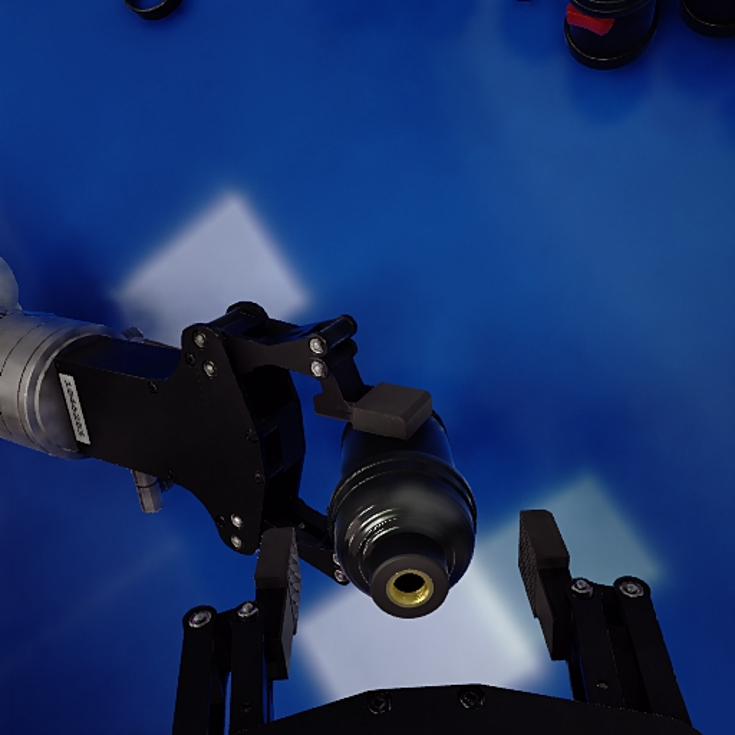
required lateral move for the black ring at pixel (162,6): left
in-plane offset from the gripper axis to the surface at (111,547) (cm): left 14.7, down 12.7
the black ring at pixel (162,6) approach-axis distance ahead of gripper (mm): 294
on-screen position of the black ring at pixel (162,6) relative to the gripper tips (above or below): above
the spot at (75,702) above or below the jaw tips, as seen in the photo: below
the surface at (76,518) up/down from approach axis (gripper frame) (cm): down 11.8
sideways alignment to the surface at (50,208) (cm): left 19.4
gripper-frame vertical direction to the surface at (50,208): up
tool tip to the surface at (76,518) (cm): 26.9
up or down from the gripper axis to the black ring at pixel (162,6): up
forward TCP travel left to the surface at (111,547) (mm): 158
